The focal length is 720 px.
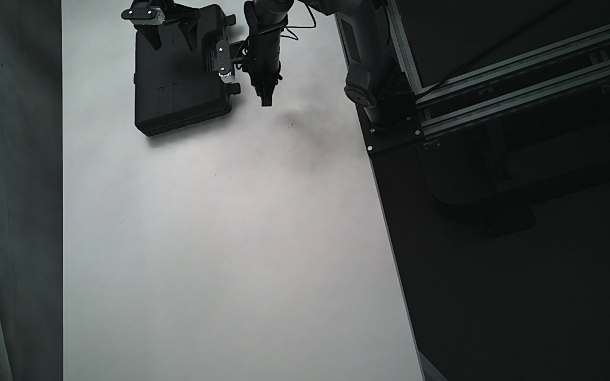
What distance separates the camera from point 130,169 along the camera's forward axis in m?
1.559

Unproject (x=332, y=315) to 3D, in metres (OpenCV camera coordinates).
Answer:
(0.048, 0.222, 1.265)

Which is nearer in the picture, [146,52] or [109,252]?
[109,252]

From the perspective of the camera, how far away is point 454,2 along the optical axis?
4.852 ft

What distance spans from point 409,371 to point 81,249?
2.456 feet

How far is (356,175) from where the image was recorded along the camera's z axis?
4.469 ft

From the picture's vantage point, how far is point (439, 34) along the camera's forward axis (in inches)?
57.51

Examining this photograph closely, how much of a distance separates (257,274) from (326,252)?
0.460 ft

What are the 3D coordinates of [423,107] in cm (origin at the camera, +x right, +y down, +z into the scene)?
(23.3, -16.3, 140.5)

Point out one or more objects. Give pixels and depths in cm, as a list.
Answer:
- black cable [475,58]: 140.5 cm

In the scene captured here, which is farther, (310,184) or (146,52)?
(146,52)

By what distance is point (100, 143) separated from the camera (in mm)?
1619

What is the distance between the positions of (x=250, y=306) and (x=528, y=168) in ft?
2.807

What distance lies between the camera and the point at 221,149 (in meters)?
1.496

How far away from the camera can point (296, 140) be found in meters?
1.441

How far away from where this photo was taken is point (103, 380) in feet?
4.495

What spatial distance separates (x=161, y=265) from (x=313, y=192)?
34.0 cm

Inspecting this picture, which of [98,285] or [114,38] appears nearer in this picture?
[98,285]
